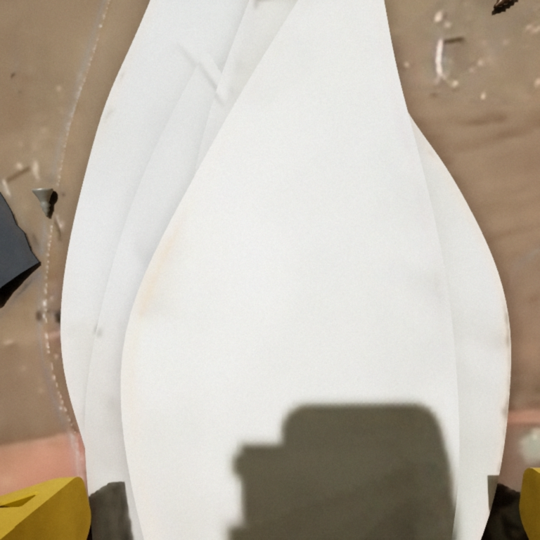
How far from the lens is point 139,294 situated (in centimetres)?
10.2

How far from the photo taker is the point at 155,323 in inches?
4.00

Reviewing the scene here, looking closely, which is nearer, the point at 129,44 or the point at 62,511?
the point at 62,511

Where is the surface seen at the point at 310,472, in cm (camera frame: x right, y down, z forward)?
(1.0, 5.2, 9.9)

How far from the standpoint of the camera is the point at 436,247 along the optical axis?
10.4 centimetres

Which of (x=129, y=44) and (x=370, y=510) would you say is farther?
(x=129, y=44)

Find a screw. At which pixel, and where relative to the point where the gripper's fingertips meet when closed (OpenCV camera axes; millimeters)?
[45,200], offset (-78, -71, 37)

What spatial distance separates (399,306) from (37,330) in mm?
113

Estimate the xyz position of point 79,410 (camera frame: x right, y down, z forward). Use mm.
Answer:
(-54, 40, 109)

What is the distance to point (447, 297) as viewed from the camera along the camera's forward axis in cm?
10.3

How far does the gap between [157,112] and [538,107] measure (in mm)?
114

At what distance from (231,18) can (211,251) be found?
0.074m

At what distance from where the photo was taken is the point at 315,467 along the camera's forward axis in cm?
9.9

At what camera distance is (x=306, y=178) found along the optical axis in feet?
0.345

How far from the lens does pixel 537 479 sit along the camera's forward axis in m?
0.078

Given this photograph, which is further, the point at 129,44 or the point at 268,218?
the point at 129,44

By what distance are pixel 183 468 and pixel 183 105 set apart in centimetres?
10.1

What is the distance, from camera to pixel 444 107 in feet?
0.383
